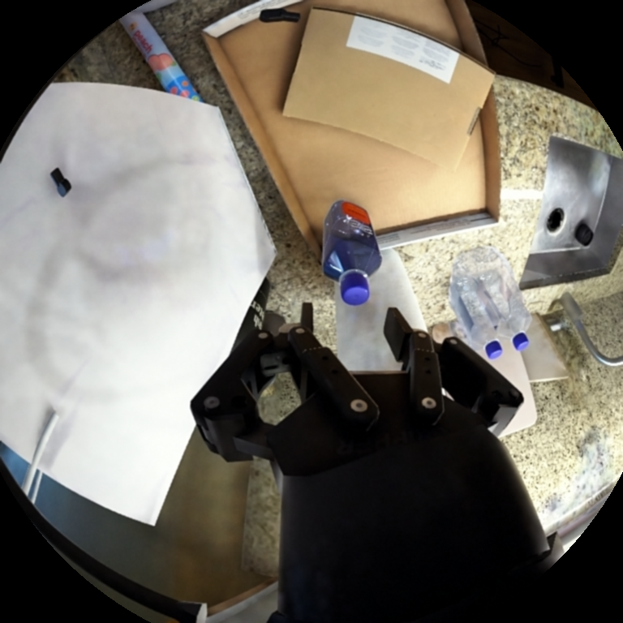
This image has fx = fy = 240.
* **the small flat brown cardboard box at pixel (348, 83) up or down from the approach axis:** up
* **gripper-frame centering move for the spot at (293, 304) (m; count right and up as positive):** (-0.066, -0.132)
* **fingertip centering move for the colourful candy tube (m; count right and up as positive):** (-0.197, 0.270)
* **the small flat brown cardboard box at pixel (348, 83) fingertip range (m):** 0.266
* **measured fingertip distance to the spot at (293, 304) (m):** 0.350
